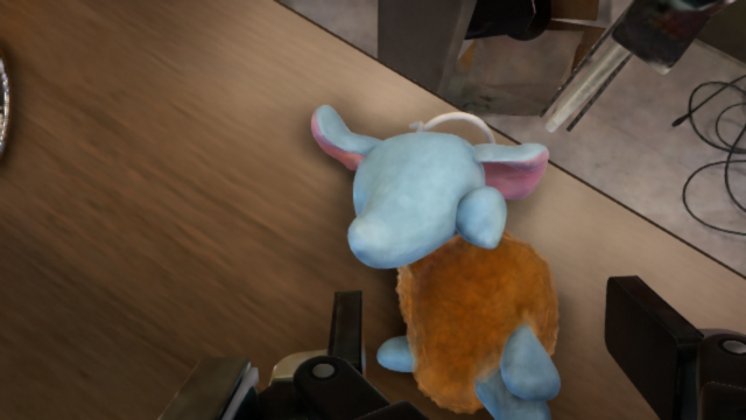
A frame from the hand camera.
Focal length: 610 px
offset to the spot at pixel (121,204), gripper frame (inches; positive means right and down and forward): (-4.3, -0.8, 1.2)
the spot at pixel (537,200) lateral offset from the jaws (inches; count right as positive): 0.9
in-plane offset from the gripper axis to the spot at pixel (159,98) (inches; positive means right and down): (-3.9, -2.1)
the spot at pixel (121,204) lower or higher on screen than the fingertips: higher
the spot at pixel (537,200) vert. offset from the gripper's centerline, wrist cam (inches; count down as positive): -0.9
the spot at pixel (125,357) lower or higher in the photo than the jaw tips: lower
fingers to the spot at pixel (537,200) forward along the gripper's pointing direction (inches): 1.1
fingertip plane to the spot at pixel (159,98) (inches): 1.8
